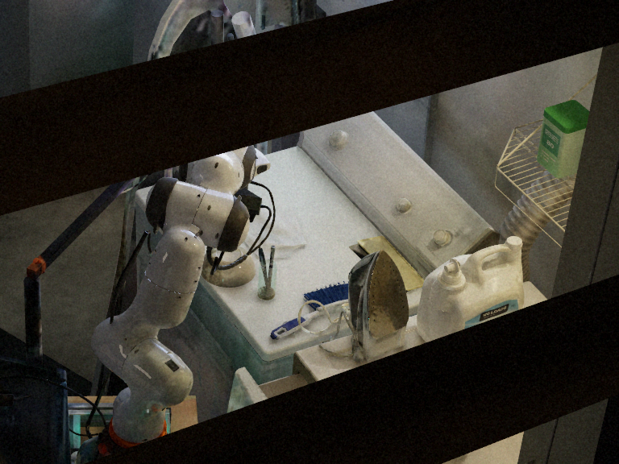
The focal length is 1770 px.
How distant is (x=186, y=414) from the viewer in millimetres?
4129

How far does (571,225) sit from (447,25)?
0.659 metres

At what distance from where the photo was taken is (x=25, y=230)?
600.0 cm

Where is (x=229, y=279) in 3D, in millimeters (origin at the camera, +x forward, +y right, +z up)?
(4333, -196, -117)

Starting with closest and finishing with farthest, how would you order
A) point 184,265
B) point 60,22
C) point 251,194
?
point 184,265 < point 251,194 < point 60,22

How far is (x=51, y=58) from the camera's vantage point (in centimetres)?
595.2

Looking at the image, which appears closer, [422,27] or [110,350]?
[422,27]

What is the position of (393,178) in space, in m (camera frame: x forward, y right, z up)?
(4.563, 0.217, 0.138)

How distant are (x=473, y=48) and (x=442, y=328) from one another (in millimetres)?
1644

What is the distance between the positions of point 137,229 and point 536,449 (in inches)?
68.47

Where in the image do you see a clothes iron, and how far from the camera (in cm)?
(374, 313), 398.5 cm

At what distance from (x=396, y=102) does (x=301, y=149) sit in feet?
7.887

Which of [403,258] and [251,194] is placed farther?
[403,258]

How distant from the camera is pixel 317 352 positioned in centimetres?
405.7

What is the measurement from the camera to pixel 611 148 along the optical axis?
2780 millimetres

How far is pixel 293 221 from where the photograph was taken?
179.08 inches

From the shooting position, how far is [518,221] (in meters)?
4.367

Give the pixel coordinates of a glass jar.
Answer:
[269, 278]

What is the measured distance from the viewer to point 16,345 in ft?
18.158
